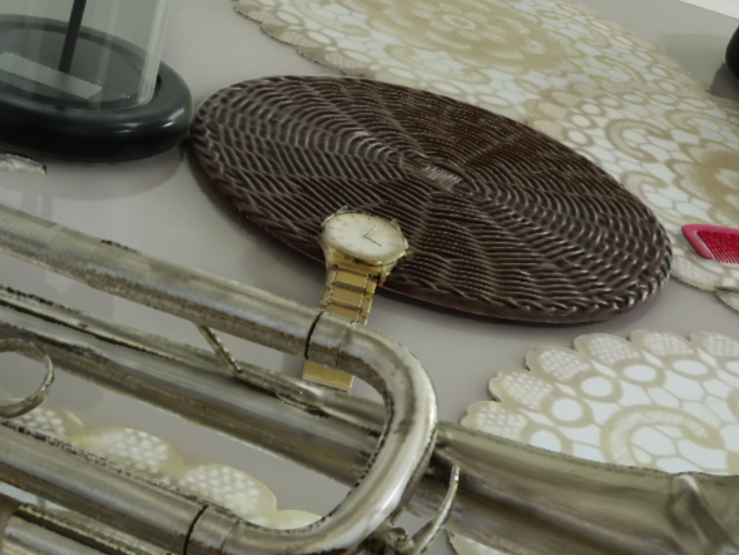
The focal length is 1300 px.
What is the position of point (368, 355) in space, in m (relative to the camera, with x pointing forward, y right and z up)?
(0.337, 0.000, -0.020)

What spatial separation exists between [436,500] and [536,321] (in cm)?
22.2

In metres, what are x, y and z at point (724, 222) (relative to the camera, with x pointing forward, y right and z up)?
(0.736, 0.200, 0.031)

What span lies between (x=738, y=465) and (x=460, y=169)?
23.5cm

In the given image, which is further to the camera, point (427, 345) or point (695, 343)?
point (695, 343)

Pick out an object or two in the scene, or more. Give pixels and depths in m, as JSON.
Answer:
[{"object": "lace doily", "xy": [395, 13], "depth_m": 0.910}, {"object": "gold wristwatch", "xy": [370, 252], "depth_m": 0.530}, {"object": "brown wicker trivet", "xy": [271, 150], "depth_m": 0.638}, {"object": "glass dome", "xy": [43, 125], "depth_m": 0.571}]

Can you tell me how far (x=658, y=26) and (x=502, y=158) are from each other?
434mm

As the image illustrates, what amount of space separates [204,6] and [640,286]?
0.353 metres

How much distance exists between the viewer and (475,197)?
0.656m

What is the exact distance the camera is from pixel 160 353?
1.252 feet

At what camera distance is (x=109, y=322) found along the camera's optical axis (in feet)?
1.285

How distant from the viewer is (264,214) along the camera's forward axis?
1.892ft

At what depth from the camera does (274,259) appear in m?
0.558

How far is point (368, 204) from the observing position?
2.011 ft

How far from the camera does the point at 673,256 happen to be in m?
0.676

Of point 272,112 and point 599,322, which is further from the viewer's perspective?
point 272,112

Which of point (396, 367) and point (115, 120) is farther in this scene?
point (115, 120)

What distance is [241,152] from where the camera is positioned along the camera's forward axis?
0.626 m
